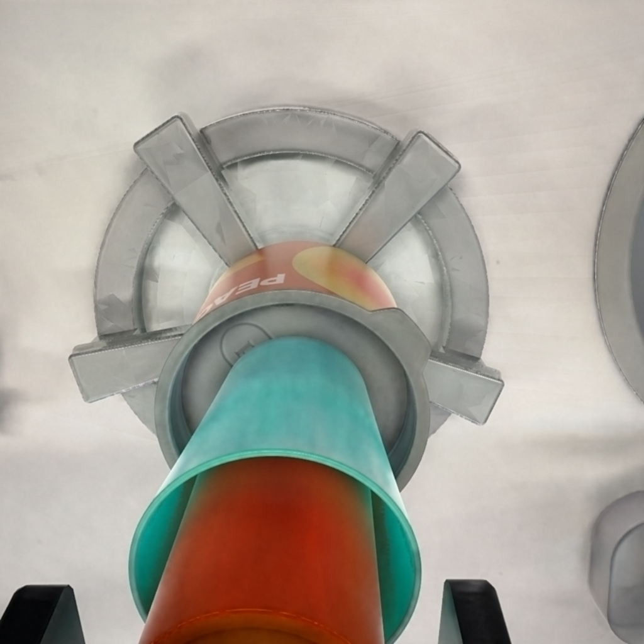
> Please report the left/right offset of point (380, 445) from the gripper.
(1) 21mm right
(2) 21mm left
(1) 21mm right
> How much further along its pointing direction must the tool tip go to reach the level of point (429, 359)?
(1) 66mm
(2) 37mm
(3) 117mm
(3) 117mm
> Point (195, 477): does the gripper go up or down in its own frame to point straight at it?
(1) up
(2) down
(2) down
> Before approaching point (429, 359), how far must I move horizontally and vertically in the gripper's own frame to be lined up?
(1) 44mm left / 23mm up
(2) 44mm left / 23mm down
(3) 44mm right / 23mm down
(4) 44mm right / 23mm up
(3) 44mm right / 23mm down
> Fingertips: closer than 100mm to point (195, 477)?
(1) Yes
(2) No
(1) Yes
